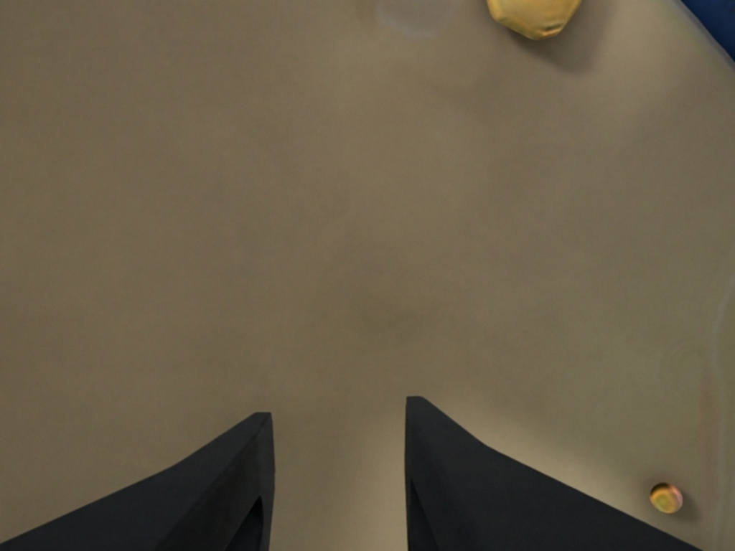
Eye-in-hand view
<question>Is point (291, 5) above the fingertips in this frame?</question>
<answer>Yes.</answer>
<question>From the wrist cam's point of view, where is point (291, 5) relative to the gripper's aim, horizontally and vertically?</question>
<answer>10 mm left and 66 mm up.</answer>
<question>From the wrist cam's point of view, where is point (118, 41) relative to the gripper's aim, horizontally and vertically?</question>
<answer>43 mm left and 59 mm up.</answer>
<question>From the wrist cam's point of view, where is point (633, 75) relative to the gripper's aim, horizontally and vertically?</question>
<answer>56 mm right and 53 mm up.</answer>
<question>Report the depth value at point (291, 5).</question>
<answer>Around 143 mm.</answer>
